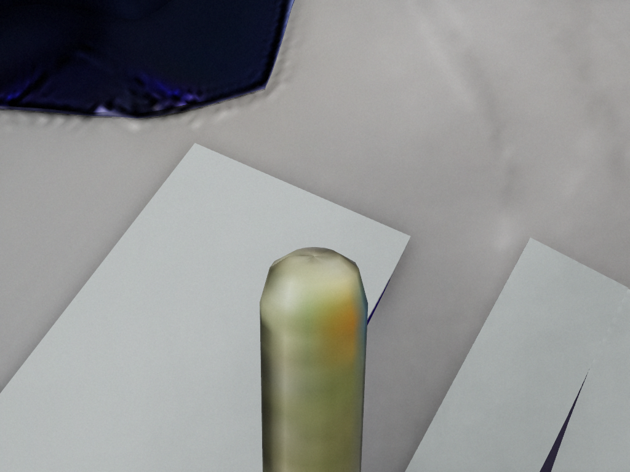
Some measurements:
How much distance separates the camera from the spot at 119,5? Roughly is fine. 33 cm
In this picture, how far from the camera is the spot at 43,372? Roughly is fine. 25 cm
Would the spot at 350,455 be more than 4 cm from the camera in this shot? yes
From the camera, how far is the spot at 151,31? Roughly is fine. 33 cm
